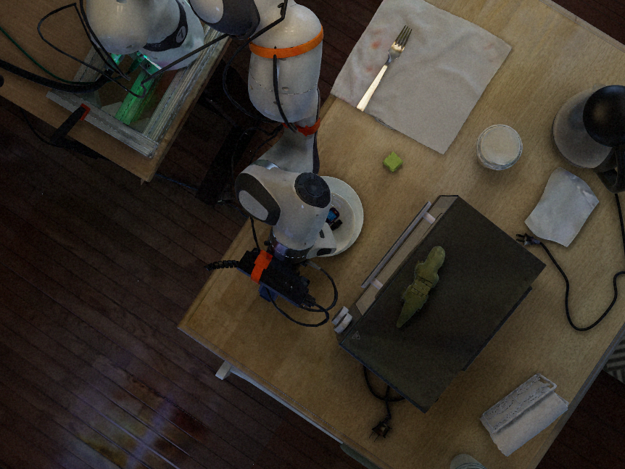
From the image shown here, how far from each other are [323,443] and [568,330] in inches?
46.23

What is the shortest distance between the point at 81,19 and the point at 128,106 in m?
0.21

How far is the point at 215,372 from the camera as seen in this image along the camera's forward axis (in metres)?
2.51

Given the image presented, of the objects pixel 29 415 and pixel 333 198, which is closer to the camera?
pixel 333 198

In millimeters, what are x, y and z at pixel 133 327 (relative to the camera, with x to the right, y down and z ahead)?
(-619, 321, 2539)

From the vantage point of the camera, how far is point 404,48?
5.165 feet

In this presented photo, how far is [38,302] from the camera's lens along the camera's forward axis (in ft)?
8.44

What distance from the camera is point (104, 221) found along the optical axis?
2.56 m

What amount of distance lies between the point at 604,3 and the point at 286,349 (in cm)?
167.7

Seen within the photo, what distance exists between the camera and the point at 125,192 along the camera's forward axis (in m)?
2.56

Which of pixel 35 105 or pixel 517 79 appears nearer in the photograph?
pixel 517 79

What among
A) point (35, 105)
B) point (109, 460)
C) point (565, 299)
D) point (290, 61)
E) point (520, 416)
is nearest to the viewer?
point (290, 61)

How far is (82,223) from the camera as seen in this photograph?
256.7cm

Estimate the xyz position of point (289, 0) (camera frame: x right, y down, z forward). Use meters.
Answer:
(-0.034, -0.344, 1.079)

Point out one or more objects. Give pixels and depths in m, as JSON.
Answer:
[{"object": "black toaster oven", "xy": [470, 275], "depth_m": 1.349}, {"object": "glass electric kettle", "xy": [613, 115], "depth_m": 1.320}, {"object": "white cloth napkin", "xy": [441, 86], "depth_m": 1.565}, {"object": "fork", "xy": [367, 96], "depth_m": 1.574}]

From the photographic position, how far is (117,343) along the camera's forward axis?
254.2 cm

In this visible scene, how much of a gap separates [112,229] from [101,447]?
2.480 ft

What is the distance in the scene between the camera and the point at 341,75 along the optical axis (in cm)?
158.6
